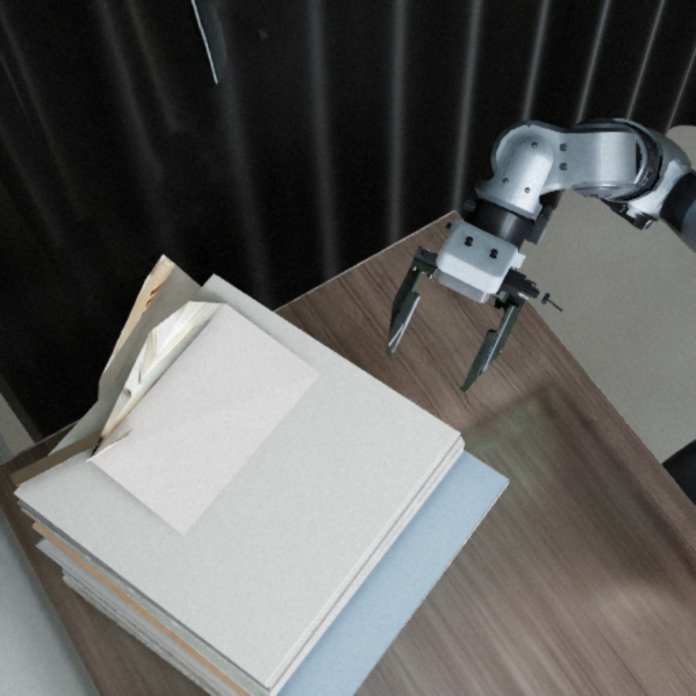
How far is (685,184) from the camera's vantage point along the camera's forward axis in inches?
38.94

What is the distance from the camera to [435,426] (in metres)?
0.942

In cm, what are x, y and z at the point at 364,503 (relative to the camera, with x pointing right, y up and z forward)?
(1.3, -11.9, 91.5)

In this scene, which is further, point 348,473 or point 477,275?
point 348,473

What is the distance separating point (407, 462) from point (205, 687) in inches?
11.05

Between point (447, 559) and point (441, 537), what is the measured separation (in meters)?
0.019

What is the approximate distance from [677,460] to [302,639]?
0.547 m

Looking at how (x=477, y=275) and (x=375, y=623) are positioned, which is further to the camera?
(x=375, y=623)

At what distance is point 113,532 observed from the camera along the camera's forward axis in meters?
0.909

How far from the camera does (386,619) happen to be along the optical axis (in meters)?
0.943

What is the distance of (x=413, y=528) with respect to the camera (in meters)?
0.976

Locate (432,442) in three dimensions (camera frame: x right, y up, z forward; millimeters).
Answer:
(67, -74, 936)

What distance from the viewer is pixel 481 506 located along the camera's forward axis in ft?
3.227

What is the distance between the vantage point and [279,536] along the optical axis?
2.968 ft

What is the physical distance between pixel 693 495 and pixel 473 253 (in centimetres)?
52.4

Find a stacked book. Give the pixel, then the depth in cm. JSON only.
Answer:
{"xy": [222, 666], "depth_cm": 90.9}

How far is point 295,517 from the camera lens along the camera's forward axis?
911 millimetres

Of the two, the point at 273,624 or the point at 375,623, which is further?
the point at 375,623
